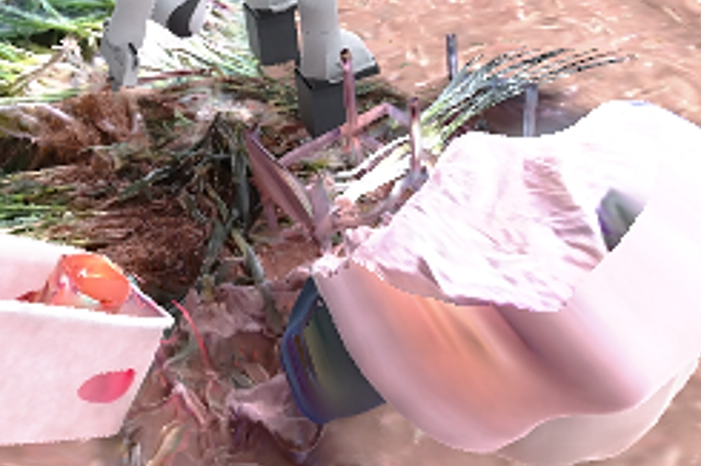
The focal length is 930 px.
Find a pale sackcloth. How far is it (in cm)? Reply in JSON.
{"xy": [510, 333], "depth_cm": 159.4}
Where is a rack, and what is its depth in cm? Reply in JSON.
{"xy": [284, 181], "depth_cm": 219.3}
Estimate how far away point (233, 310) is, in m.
2.24
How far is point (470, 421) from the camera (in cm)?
164.8
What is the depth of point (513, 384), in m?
1.59
